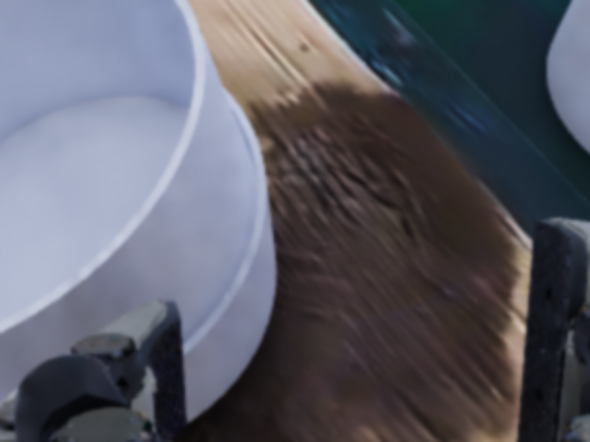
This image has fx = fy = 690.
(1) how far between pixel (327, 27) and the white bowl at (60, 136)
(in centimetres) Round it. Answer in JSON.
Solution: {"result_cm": 17}
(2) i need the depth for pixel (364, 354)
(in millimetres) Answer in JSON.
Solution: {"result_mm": 311}
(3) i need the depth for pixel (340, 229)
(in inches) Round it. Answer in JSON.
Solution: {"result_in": 14}
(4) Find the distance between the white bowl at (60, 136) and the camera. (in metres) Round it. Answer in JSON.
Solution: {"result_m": 0.32}
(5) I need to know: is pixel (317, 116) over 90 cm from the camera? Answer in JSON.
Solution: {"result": false}
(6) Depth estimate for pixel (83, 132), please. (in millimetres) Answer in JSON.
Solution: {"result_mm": 322}
